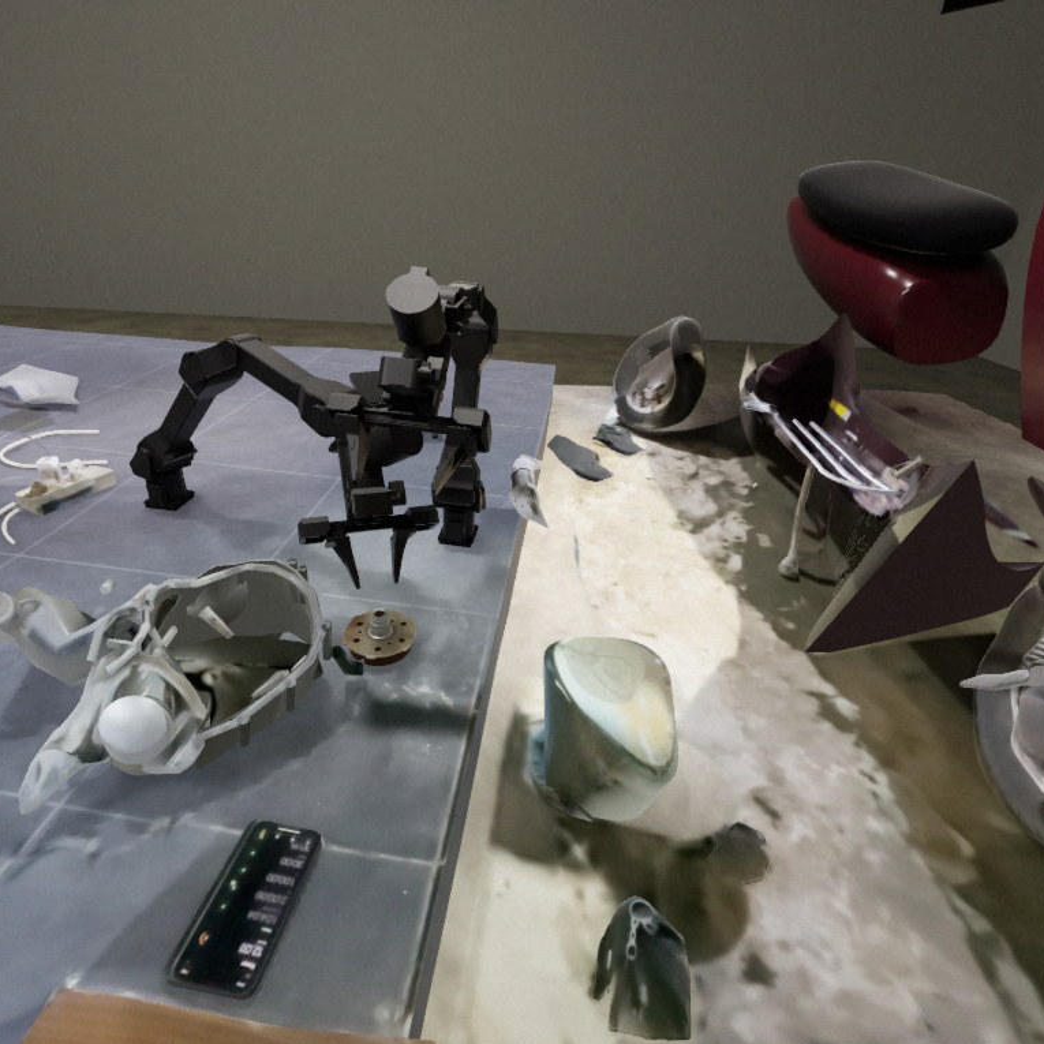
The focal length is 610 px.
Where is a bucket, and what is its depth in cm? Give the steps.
Pixel: (602, 681)
Opposite edges: (609, 637), (609, 820)
Apparent size = 820 - 637 = 183 px
Actual size ≈ 23.8 cm
Distance from the camera = focal length × actual size / apparent size = 610 × 23.8 / 183 = 79.3 cm
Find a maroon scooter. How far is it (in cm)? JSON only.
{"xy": [924, 229], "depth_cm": 122.2}
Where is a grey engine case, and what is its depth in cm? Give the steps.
Pixel: (236, 657)
Opposite edges: (144, 587), (191, 764)
Apparent size = √((191 - 144)² + (764 - 587)²) = 183 px
Actual size ≈ 19.9 cm
Distance from the camera = focal length × actual size / apparent size = 610 × 19.9 / 183 = 66.3 cm
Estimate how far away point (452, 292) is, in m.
0.74
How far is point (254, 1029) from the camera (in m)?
0.47
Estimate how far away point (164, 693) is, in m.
0.63
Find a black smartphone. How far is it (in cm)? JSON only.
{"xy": [228, 916], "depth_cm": 54.0}
